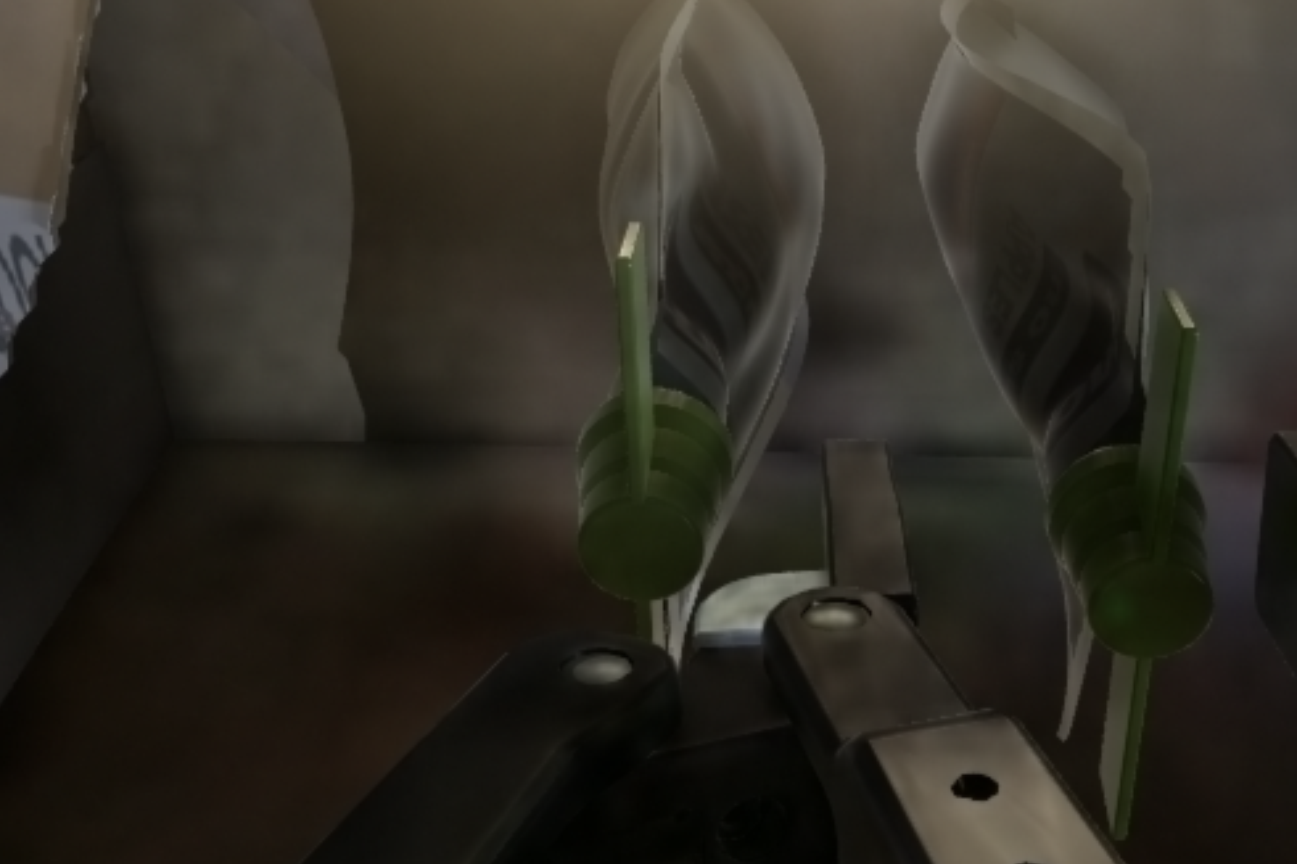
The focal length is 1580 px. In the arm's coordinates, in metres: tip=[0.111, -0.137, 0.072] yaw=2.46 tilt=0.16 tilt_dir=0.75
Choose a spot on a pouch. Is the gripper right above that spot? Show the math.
Pouch: at (1073, 233)
Spot straight below the gripper: (1064, 483)
Error right in the picture ~ 0.003 m
Error up in the picture ~ 0.019 m
Picture right, in the arm's axes = (cos(yaw), sin(yaw)) = (cos(2.46), sin(2.46)) = (-0.777, 0.630)
Picture up, in the arm's axes = (-sin(yaw), cos(yaw)) = (-0.630, -0.777)
Move = error right * picture right + error up * picture up = 0.003 * (-0.777, 0.630) + 0.019 * (-0.630, -0.777) = (-0.014, -0.013) m
New position = tip + move = (0.111, -0.137) + (-0.014, -0.013) = (0.097, -0.150) m
Distance to move = sqrt((-0.014)**2 + (-0.013)**2) = 0.019 m
Lined up (within 0.02 m)? 0.019 < 0.02, so yes
